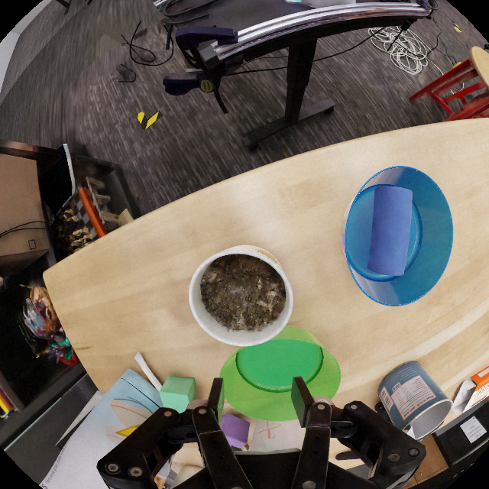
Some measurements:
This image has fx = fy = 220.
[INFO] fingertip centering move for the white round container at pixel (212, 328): 0.037 metres to the left, then 0.036 metres up.
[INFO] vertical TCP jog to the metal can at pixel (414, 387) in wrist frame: 0.059 metres down.
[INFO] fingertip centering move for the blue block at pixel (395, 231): 0.117 metres to the right, then 0.117 metres up.
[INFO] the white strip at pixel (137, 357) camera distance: 0.245 metres.
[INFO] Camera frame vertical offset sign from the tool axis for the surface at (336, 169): Up.
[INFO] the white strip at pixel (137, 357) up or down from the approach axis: Down.
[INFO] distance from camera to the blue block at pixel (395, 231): 0.153 metres.
